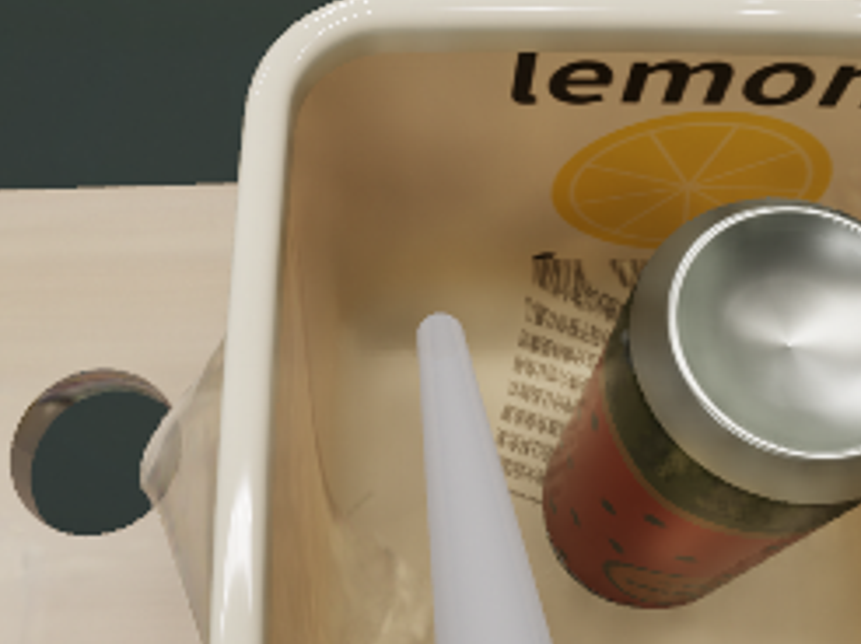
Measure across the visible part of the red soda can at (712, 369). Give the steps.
Real span ≈ 5.8 cm
Opposite edges: (647, 259), (811, 535)
Span in pixels = √((811 − 647)² + (535 − 259)²) = 321 px
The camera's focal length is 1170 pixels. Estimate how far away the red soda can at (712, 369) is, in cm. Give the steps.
Depth = focal length × real span ÷ span in pixels = 1170 × 5.8 ÷ 321 = 21.1 cm
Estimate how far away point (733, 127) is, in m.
0.259
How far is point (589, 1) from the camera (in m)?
0.223
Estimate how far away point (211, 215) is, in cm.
37.2
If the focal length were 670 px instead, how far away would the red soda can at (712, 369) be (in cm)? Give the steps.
Depth = focal length × real span ÷ span in pixels = 670 × 5.8 ÷ 321 = 12.1 cm
